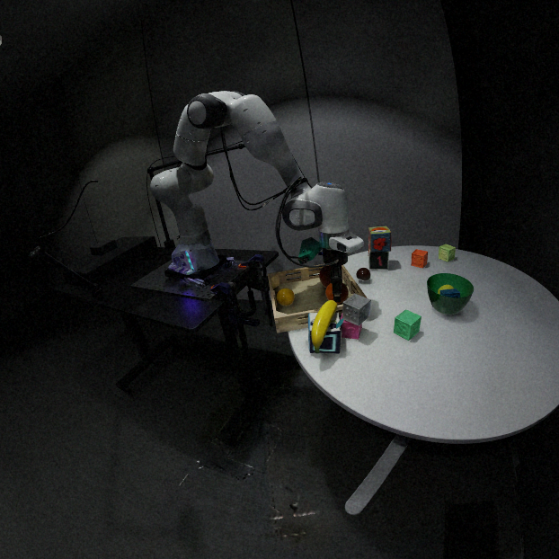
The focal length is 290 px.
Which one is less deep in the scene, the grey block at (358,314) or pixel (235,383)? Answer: The grey block at (358,314) is nearer the lens.
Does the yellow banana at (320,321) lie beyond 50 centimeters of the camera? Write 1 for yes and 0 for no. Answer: 1
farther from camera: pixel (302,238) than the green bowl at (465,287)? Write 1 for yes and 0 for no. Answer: 1
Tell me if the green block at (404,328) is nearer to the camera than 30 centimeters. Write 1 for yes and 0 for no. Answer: 0
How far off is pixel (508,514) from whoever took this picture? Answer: Roughly 62.1 centimeters.
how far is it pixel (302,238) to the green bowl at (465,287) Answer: Close to 140.3 centimeters.
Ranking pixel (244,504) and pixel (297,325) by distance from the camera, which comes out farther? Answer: Pixel (244,504) is further.
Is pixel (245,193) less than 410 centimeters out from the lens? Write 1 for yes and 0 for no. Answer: 1
